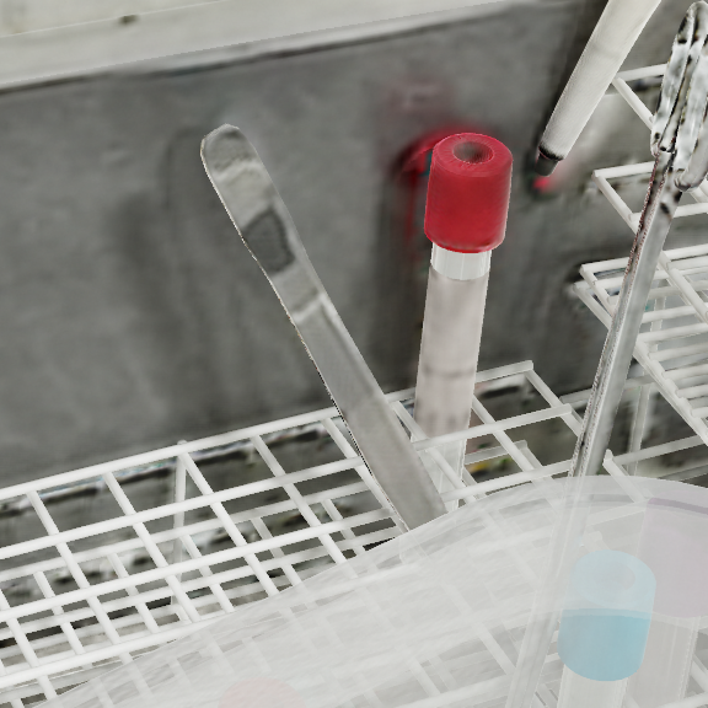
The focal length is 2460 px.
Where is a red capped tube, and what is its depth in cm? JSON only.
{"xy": [459, 325], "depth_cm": 51.8}
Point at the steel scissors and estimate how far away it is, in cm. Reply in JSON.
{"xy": [690, 111], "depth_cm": 43.5}
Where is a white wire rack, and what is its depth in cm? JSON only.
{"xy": [121, 643], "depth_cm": 47.7}
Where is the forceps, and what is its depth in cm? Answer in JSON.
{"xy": [304, 296], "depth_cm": 46.7}
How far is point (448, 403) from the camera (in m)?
0.530
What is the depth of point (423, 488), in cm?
48.9
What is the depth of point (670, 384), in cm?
51.1
